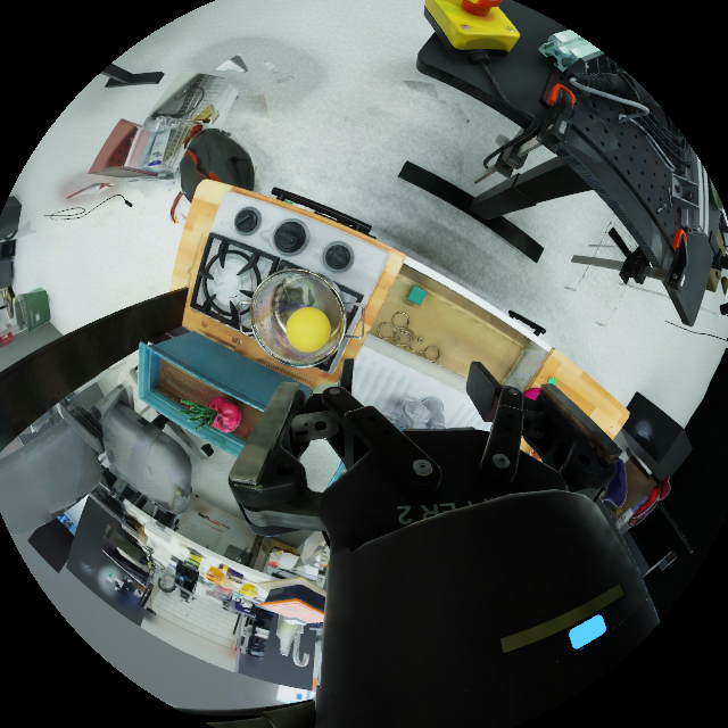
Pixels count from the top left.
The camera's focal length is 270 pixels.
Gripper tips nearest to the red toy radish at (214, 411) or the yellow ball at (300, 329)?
the yellow ball
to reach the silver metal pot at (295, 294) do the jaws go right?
no
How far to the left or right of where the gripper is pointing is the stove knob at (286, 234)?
left 14.5 cm
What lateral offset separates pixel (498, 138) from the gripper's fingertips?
right 17.5 cm
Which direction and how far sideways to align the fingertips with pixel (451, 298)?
right 13.2 cm
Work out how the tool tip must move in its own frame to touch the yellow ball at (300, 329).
left 11.3 cm, down 2.5 cm, forward 16.4 cm
